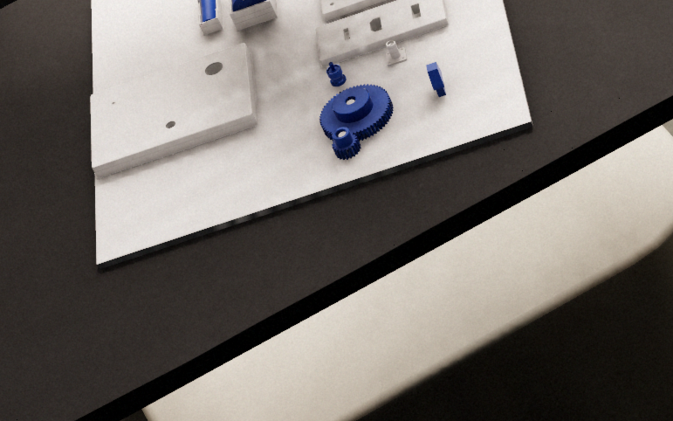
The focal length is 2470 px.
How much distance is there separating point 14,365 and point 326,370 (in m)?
0.607

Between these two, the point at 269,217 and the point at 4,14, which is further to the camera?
the point at 4,14

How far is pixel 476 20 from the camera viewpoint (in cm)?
213.5

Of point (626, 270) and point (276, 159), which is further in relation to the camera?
point (626, 270)

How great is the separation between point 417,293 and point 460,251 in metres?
0.069

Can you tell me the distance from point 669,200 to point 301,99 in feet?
1.937

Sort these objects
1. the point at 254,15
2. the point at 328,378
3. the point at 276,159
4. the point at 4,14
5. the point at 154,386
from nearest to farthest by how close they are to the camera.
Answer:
the point at 154,386 < the point at 276,159 < the point at 254,15 < the point at 4,14 < the point at 328,378

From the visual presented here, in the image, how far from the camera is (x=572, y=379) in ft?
8.514

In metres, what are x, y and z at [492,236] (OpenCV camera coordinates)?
(0.167, 0.027, 2.638)

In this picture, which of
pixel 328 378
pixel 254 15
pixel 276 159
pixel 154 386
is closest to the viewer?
pixel 154 386

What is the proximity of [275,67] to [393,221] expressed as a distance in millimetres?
255

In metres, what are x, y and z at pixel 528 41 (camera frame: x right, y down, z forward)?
(0.163, -0.144, 2.100)

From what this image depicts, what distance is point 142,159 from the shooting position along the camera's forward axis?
2.147 metres

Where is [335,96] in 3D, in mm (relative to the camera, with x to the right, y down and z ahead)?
(-1, -97, 2109)

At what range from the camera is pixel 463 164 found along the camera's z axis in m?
2.014

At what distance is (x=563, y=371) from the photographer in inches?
101.74

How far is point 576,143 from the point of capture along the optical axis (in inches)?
78.14

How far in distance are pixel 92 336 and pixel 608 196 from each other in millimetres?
786

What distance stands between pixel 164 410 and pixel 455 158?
70.2 centimetres

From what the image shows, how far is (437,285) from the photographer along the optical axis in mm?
2612

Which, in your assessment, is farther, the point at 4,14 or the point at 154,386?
the point at 4,14

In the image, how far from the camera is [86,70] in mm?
2293

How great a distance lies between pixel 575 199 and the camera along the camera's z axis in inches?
103.77
